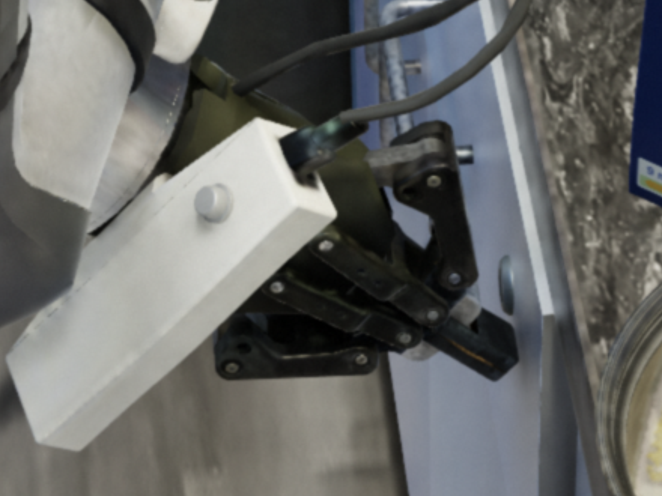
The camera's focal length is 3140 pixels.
How far does the camera sit from point (155, 188)? Answer in centimeters. Roughly is fine. Leave out the unit.
102
How far does the camera sit from point (196, 292)? Answer in centimeters. Roughly is fine. Leave out the unit.
99
How far does the camera sit from point (444, 148)? Answer in centimeters. Roughly is fine. Leave out the unit.
109
